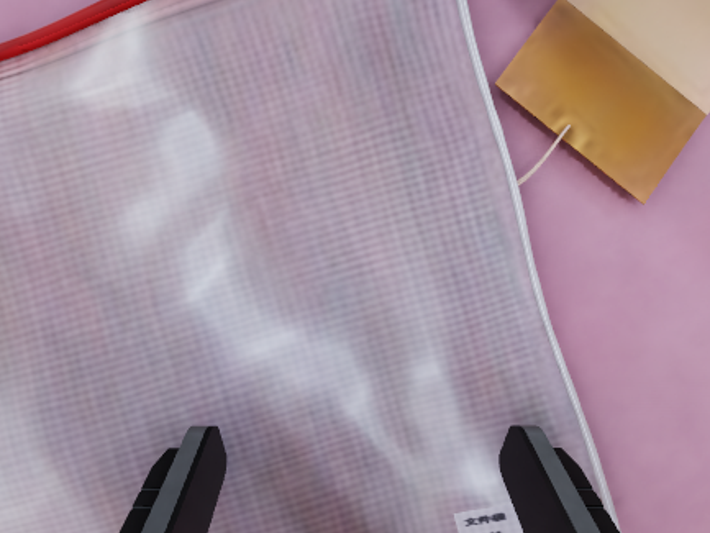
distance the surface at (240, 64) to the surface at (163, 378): 112 millimeters.
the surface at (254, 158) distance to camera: 118 millimeters.
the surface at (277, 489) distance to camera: 121 millimeters.
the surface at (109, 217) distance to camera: 115 millimeters.
